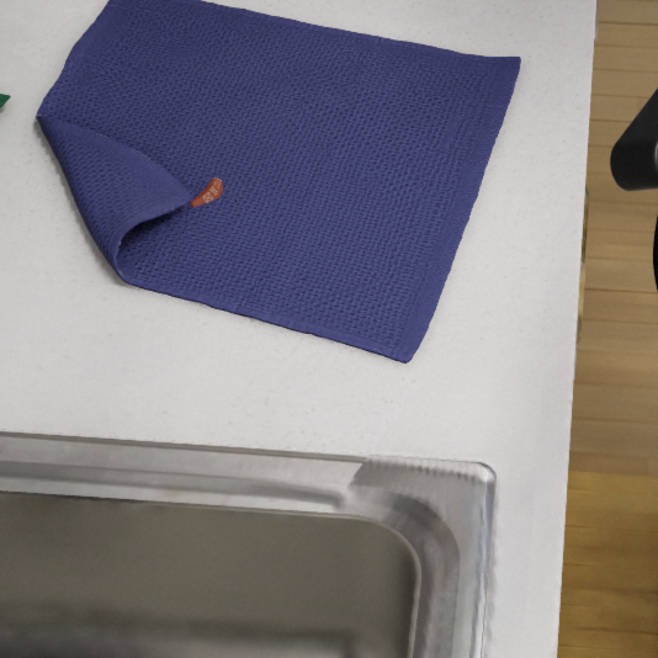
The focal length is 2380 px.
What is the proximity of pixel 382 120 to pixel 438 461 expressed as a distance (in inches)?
14.21

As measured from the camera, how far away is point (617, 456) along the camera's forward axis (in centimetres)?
270.5

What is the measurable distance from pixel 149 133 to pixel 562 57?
32.8 cm

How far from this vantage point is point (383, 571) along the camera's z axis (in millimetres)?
1501

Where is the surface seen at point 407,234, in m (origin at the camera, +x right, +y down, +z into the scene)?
(0.055, -0.067, 1.682)

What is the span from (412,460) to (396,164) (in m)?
0.305

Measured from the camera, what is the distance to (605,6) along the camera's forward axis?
11.053 ft

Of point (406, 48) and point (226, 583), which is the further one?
point (406, 48)

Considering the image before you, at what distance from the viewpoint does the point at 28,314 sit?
1631 mm

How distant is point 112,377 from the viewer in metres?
1.582

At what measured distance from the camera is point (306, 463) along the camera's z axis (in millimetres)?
1513

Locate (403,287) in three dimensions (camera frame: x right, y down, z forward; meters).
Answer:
(0.051, -0.028, 1.640)

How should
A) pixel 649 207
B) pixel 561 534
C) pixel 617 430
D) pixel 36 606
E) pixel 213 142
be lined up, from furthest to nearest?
pixel 649 207 → pixel 617 430 → pixel 213 142 → pixel 36 606 → pixel 561 534

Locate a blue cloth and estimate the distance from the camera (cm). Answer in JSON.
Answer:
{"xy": [166, 168], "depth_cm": 174.3}

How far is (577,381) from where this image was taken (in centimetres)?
279.8

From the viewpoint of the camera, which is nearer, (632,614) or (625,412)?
(632,614)

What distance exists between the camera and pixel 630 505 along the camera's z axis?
8.687ft

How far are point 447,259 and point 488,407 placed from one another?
0.147 m
